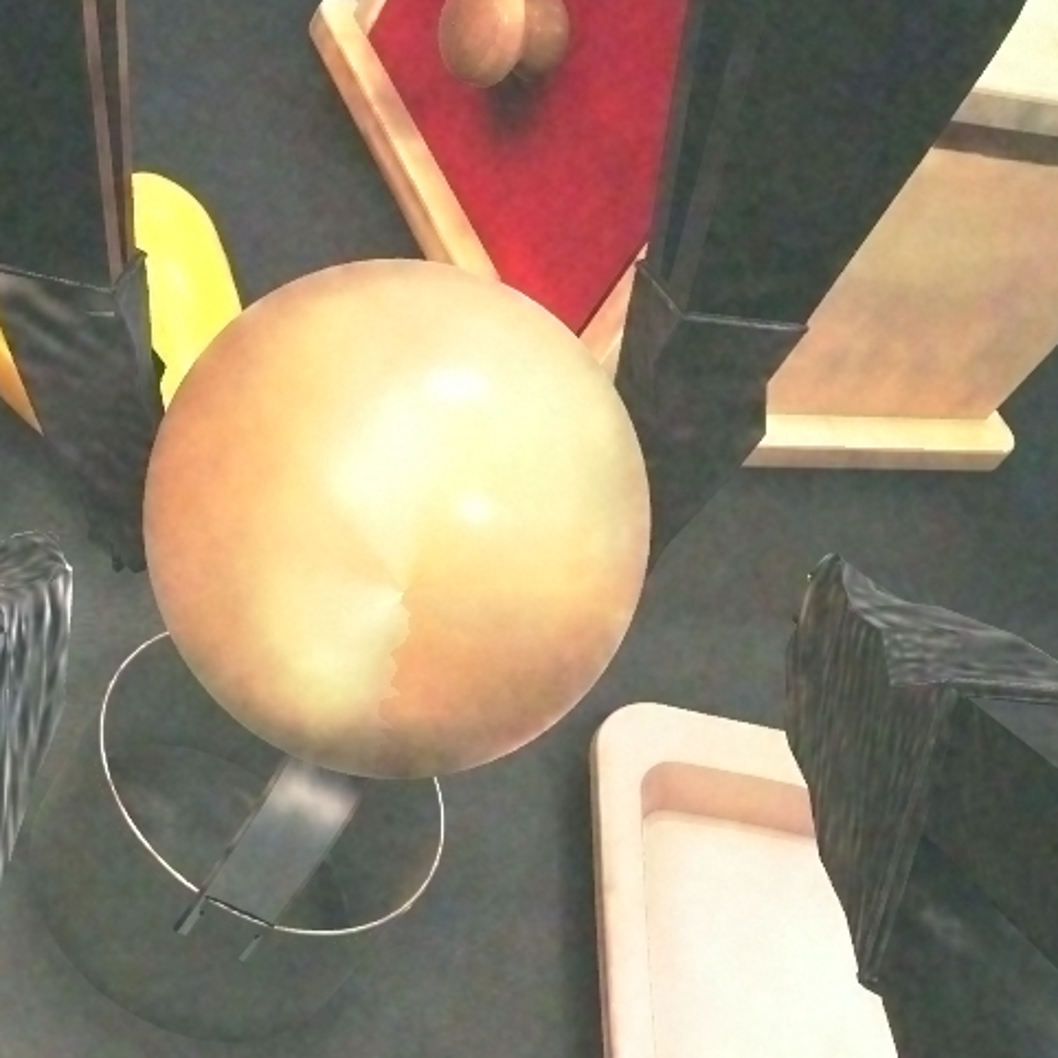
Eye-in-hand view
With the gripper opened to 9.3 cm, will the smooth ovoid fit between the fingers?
yes
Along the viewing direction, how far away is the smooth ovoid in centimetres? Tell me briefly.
The smooth ovoid is at a depth of 14.3 cm.
